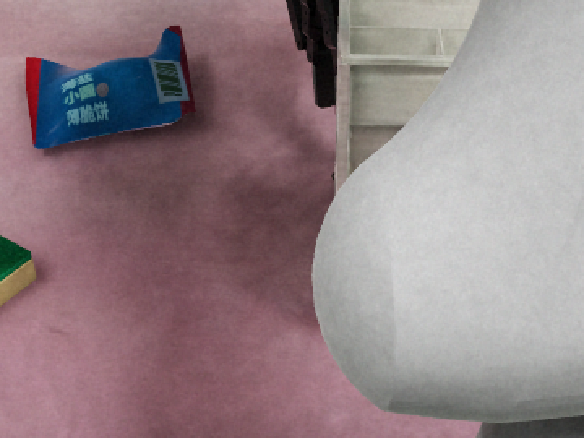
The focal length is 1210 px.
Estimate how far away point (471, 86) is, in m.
0.411
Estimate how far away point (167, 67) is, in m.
1.075
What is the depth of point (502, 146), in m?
0.398
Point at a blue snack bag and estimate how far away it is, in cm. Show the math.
Location: (70, 112)
Edge pixels: (27, 102), (189, 71)
Span in the image = √((189 - 27)² + (102 - 71)²) = 165 px
Actual span ≈ 14.7 cm
Distance from the camera = focal length · actual span / span in the image = 1210 · 14.7 / 165 = 107.8 cm
